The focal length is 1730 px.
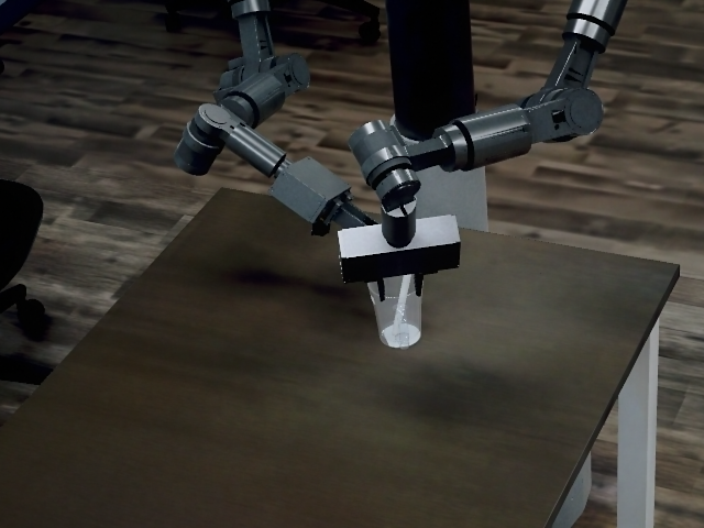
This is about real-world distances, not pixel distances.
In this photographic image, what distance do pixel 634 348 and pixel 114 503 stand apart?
796 mm

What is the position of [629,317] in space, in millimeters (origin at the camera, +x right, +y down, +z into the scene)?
(423, 81, 2644)

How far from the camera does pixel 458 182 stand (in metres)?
2.97

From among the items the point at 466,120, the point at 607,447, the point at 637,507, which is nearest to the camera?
the point at 466,120

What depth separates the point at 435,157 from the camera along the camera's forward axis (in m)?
2.29

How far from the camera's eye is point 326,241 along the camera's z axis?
2.89m

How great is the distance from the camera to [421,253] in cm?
238.4

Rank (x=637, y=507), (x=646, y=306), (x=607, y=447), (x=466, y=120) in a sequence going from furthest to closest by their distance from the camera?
1. (x=607, y=447)
2. (x=637, y=507)
3. (x=646, y=306)
4. (x=466, y=120)

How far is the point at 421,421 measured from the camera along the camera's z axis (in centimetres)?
248.3

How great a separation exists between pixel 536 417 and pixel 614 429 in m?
1.20

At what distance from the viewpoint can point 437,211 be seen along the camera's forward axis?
299.7 cm

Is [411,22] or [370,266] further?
[411,22]

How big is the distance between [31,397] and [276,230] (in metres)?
0.55

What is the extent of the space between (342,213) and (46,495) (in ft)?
1.96

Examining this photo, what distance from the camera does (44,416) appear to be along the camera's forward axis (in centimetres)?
257.3

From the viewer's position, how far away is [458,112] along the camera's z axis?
9.552 feet

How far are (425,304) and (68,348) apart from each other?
5.039 ft

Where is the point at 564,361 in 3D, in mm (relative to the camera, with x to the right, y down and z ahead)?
(315, 144, 2569)

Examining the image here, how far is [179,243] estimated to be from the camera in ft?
9.61

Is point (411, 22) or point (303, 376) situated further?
point (411, 22)

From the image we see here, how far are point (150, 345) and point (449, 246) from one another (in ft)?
1.87

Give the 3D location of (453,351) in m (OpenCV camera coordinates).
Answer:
(0.153, 0.132, 2.613)
